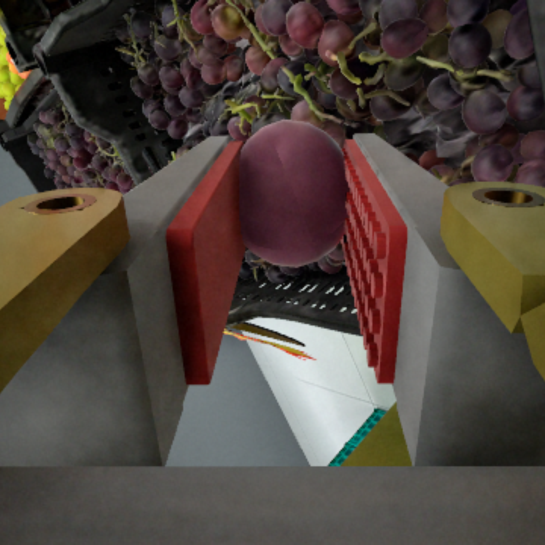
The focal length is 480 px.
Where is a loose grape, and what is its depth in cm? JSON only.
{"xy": [289, 155], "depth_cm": 8.6}
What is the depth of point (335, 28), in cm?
32.5
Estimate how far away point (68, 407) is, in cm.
4.6
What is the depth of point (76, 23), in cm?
47.3
